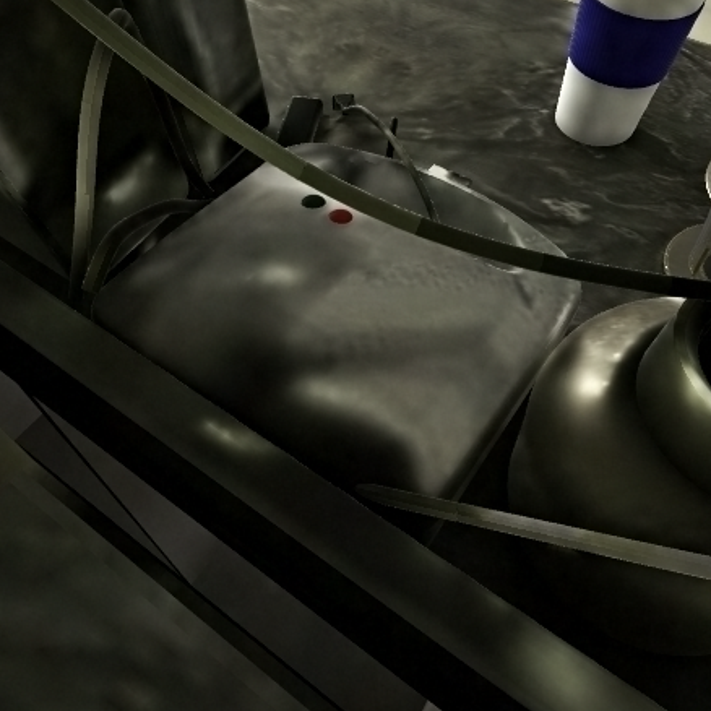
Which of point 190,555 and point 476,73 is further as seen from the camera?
point 190,555

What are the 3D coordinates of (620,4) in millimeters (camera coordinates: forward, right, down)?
(455, 185, -246)

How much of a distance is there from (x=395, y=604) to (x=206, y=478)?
101 mm

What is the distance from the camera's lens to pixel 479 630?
0.27 meters

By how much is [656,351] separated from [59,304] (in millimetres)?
296

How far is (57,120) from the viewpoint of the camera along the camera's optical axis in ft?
1.24

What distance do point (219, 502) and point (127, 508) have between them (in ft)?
1.61

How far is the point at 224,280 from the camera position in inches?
14.03

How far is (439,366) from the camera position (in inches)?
13.13

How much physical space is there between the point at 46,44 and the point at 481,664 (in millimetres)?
380

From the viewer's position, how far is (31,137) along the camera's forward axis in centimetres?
36.4

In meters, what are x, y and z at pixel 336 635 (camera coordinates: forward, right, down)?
(1.054, -0.031, 0.442)

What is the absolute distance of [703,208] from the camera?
1.717 ft

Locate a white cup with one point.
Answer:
(606,91)

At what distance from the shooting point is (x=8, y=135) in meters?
0.35

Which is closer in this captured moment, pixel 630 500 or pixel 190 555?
pixel 630 500

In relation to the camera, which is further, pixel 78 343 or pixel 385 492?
pixel 78 343

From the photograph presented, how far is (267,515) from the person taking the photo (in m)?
0.29
